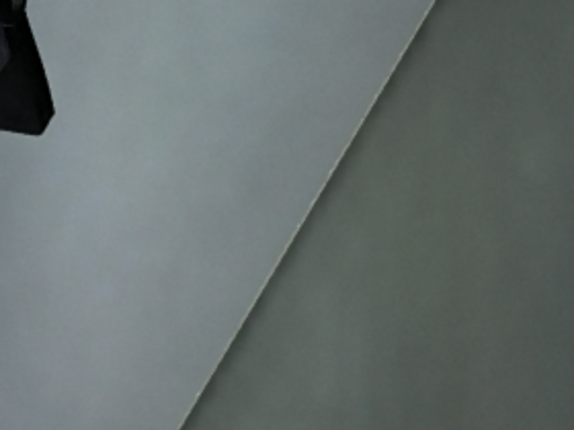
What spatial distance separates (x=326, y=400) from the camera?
1258mm

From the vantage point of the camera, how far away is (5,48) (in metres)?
0.657

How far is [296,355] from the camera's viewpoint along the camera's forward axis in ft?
4.040

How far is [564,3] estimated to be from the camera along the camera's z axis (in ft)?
4.720

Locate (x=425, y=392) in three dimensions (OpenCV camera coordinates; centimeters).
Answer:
(6.2, 7.9, 133.9)

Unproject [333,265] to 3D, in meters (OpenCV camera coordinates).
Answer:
(0.019, 0.021, 1.253)

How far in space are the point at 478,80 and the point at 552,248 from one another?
123 mm

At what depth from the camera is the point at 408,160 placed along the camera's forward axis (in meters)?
1.307

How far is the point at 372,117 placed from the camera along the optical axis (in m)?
1.274

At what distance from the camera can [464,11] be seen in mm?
1344

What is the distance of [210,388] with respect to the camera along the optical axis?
1.172 metres

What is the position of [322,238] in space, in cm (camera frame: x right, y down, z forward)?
(1.5, 1.0, 124.4)

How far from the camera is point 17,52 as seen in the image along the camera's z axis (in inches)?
25.95
